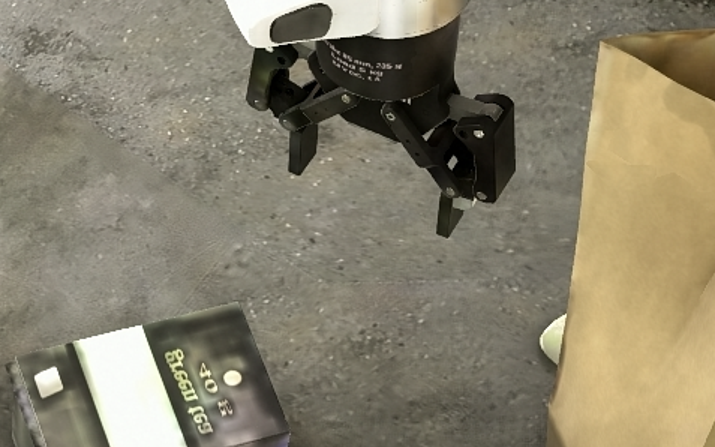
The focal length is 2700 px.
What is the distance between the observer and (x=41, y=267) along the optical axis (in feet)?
5.23

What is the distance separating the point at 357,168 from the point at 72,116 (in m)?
0.18

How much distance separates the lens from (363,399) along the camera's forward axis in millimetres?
1571

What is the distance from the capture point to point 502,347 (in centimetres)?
160.3

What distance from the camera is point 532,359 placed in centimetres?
160.1

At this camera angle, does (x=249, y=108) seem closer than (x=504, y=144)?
No

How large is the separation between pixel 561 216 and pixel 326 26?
370 mm

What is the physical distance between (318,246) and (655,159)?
0.32m

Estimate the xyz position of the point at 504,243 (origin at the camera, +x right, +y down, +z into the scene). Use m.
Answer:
(0.089, 0.012, 1.645)

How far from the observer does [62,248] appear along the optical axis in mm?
1604

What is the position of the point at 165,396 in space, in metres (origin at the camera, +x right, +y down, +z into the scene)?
(-0.103, 0.093, 1.454)

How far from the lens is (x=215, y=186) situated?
1642 mm

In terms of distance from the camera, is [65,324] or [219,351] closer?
[219,351]

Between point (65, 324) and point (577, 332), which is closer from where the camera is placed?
point (577, 332)

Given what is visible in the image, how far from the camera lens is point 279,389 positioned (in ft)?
5.14

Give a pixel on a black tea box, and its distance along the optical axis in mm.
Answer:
(156, 425), 1443 mm

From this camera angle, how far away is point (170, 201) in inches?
64.25

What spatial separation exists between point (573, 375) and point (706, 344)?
12.5 cm
